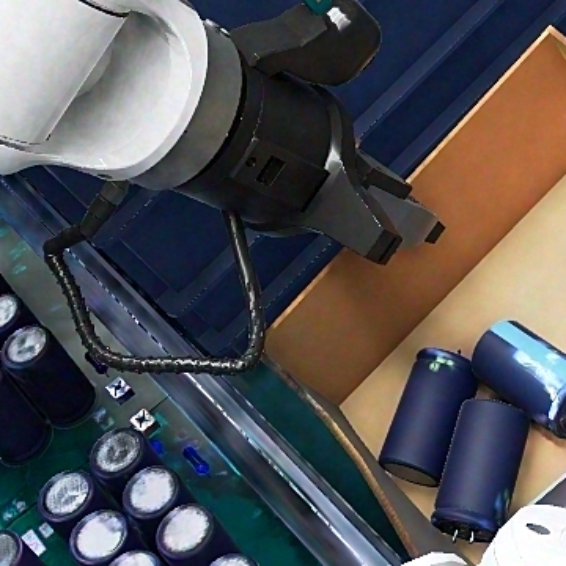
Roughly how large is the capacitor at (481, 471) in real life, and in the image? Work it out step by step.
Real span ≈ 6.9 cm
Edge pixels: (463, 539), (500, 401)
Span in pixels = sqrt((500 - 463)^2 + (539 - 401)^2) = 143 px
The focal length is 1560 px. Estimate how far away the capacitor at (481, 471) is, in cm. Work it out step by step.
Depth = focal length * real span / span in pixels = 1560 * 6.9 / 143 = 75.3 cm
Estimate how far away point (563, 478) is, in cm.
71.3
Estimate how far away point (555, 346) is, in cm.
78.9
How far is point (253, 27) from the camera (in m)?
0.681
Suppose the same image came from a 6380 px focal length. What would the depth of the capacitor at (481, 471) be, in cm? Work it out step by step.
Depth = focal length * real span / span in pixels = 6380 * 6.9 / 143 = 307.8 cm
